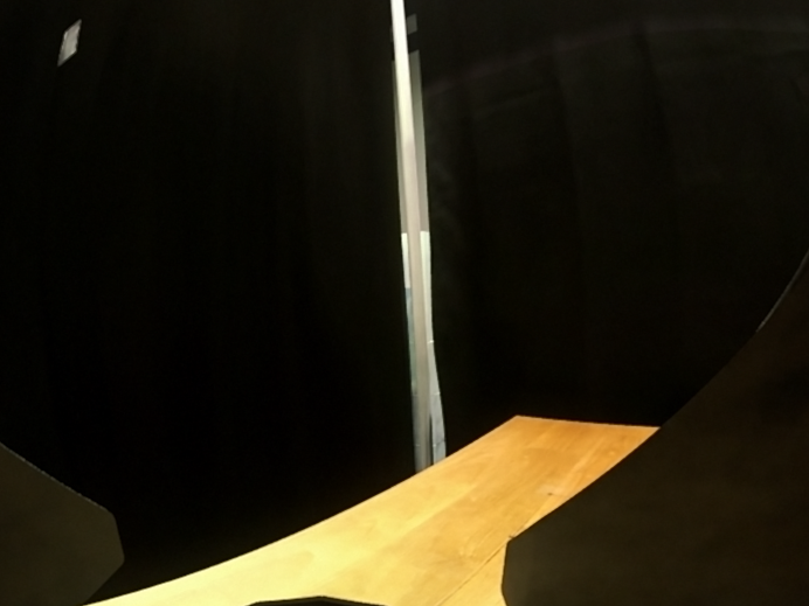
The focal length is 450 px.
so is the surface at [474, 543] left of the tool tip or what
no
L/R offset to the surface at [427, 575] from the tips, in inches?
right 1.7 in
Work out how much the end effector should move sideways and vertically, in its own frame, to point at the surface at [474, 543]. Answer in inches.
right 3.3 in, down 6.3 in
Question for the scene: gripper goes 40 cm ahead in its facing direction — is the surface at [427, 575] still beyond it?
no
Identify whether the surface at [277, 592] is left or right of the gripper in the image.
left
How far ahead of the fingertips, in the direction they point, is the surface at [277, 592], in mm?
185 mm
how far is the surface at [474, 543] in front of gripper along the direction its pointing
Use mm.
246 mm
